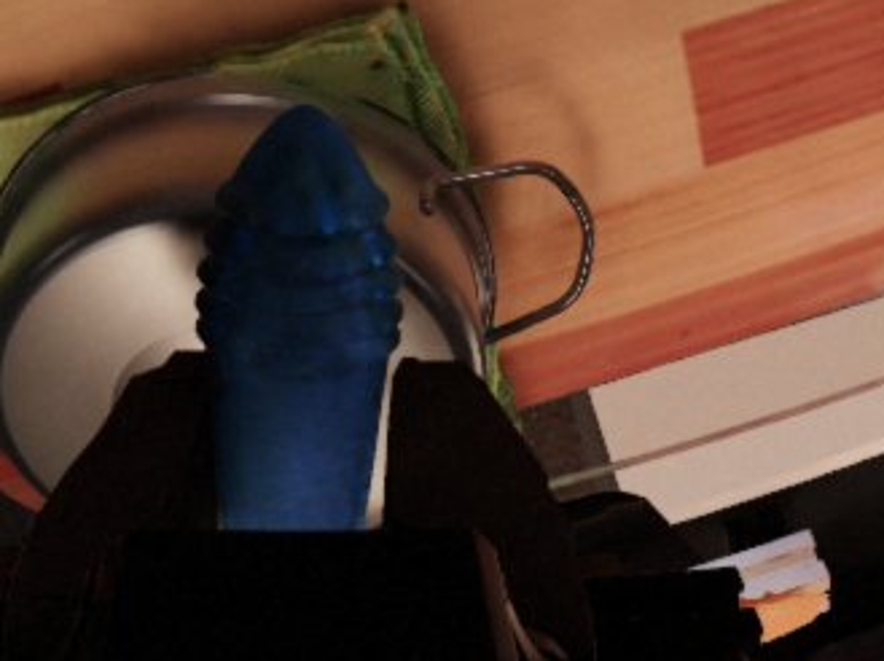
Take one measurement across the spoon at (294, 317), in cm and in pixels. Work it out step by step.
Physical size ≈ 2.5 cm
Edge pixels: (198, 317), (402, 317)
Apparent size = 402 - 198 = 204 px
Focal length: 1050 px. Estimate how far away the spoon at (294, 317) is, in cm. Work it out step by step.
Depth = focal length * physical size / apparent size = 1050 * 2.5 / 204 = 12.9 cm
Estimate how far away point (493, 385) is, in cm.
21.1
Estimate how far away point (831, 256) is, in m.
0.21
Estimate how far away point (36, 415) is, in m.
0.17
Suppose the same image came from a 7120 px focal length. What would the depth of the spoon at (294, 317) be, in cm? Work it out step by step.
Depth = focal length * physical size / apparent size = 7120 * 2.5 / 204 = 87.3 cm
